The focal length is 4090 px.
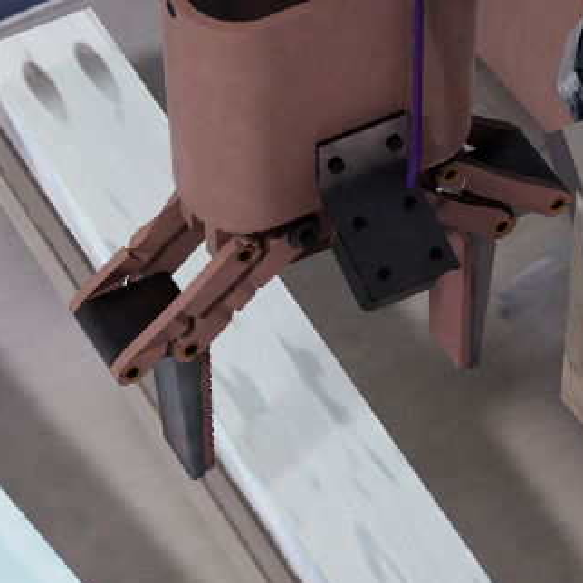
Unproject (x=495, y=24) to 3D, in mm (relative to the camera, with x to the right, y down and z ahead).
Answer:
(70, -92, 1424)

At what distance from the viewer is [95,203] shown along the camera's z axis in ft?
4.32

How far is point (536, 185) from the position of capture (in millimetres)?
1178

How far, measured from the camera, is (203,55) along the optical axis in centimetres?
107.5

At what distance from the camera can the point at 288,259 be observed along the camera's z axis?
1.15 meters

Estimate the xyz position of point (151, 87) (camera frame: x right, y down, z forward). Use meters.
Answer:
(-0.049, -0.071, 1.436)

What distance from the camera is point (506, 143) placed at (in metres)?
1.20

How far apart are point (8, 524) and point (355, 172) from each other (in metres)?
0.18

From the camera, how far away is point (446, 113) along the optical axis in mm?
1128

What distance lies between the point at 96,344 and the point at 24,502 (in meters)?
0.17

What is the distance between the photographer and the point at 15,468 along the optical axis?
4.339ft

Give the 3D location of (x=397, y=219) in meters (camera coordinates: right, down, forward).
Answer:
(0.029, -0.019, 1.120)

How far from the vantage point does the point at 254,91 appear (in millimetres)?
1082

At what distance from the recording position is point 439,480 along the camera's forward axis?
1.32 m
